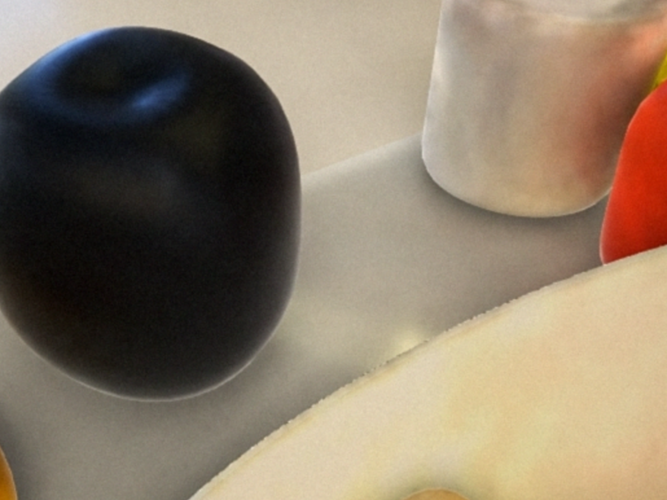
Let me know the depth of the black round toy at pixel (66, 194). [mm]
Answer: Seen from the camera, the black round toy at pixel (66, 194) lies at a depth of 94 millimeters.
depth from camera for the whitish cylinder at pixel (573, 26)
[mm]
Answer: From where the picture was taken, the whitish cylinder at pixel (573, 26) is about 133 millimeters away.
Let me know the depth of pixel (440, 131). [mm]
Answer: Relative to the camera, pixel (440, 131) sits at a depth of 163 millimeters.
distance from camera to pixel (92, 62)? [mm]
Answer: From where the picture was taken, pixel (92, 62) is about 110 millimeters away.
